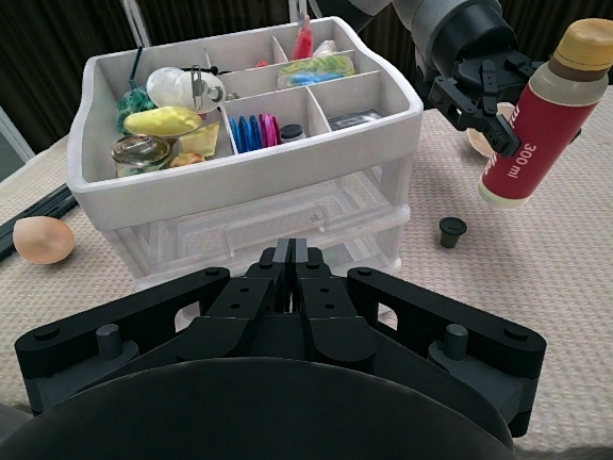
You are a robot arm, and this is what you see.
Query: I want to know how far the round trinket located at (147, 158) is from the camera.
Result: 200 mm.
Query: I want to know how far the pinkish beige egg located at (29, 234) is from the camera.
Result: 394 mm.
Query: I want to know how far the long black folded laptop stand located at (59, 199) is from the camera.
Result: 526 mm.
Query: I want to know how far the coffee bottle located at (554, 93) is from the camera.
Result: 251 mm.
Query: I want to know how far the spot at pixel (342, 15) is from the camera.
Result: 375 mm.
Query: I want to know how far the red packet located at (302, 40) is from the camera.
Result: 253 mm.
